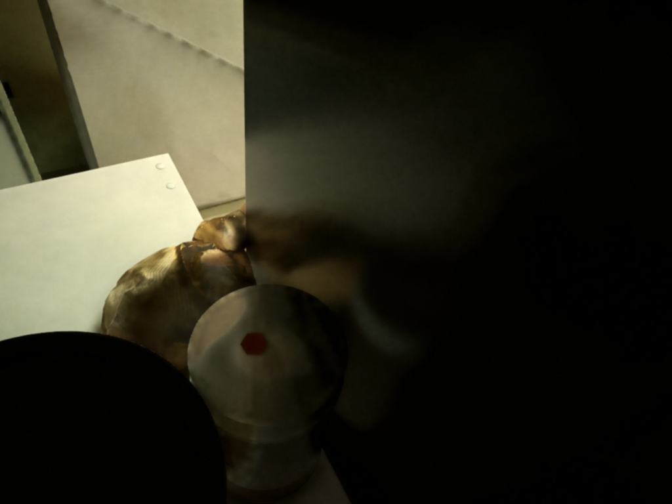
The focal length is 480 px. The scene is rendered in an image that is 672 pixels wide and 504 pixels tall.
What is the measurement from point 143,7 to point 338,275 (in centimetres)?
111.4

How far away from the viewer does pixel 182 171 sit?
151.3cm

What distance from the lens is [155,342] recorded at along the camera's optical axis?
0.368 meters

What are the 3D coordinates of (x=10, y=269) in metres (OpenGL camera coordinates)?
(-0.300, -0.016, -0.444)

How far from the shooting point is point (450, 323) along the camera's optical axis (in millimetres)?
205

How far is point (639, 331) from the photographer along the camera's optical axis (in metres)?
0.130

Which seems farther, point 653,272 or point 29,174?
point 29,174

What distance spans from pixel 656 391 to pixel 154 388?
0.646 ft

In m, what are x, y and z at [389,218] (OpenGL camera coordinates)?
(0.025, 0.015, -0.221)

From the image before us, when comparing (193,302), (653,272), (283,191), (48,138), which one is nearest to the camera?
(653,272)

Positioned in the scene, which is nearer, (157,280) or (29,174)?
(157,280)

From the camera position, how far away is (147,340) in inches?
14.52

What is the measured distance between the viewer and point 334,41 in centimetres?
21.6

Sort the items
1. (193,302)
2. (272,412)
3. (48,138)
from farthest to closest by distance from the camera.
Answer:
(48,138), (193,302), (272,412)

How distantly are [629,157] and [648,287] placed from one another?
34 millimetres

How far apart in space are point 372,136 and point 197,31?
3.913 feet

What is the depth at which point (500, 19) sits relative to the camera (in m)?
0.138

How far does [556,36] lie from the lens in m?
0.125

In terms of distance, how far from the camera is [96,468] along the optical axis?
0.199 meters

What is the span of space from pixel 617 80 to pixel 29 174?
101.2cm

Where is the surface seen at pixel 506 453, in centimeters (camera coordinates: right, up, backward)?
(7.0, -8.3, -19.8)

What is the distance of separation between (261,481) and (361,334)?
0.117 meters

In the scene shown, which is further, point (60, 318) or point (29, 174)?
point (29, 174)
